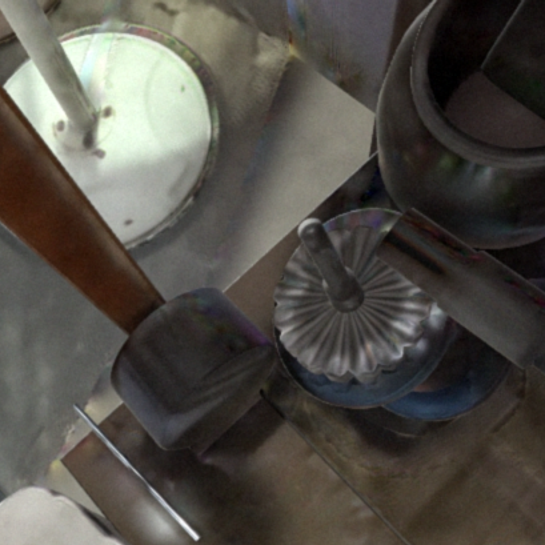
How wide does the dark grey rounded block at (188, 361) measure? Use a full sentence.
For the dark grey rounded block at (188, 361), the width is 12.7 centimeters.
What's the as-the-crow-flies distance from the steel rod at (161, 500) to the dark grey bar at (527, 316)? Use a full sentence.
The distance from the steel rod at (161, 500) to the dark grey bar at (527, 316) is 42.8 centimeters.
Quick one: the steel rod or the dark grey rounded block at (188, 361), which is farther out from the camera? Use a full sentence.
Measured from the camera, the farther of the dark grey rounded block at (188, 361) and the steel rod is the steel rod.
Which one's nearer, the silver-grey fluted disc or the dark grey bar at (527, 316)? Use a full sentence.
Checking the silver-grey fluted disc against the dark grey bar at (527, 316), the one with less depth is the dark grey bar.
